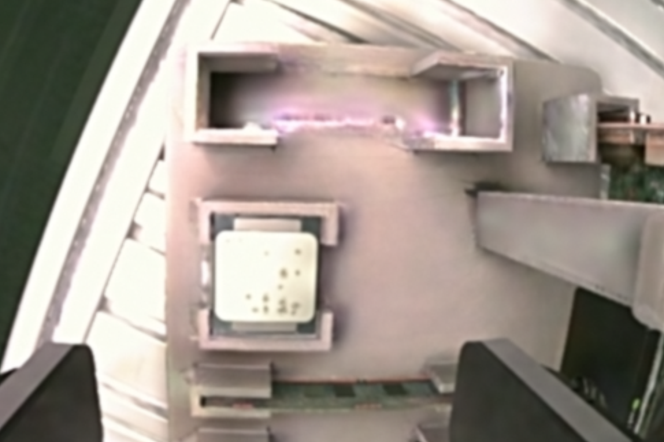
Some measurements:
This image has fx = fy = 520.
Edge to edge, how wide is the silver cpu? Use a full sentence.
Width-wise, the silver cpu comes in at 1.7 inches.
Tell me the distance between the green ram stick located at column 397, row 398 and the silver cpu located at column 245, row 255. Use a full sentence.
Measured in 3D, the distance from the green ram stick located at column 397, row 398 to the silver cpu located at column 245, row 255 is 3.7 inches.
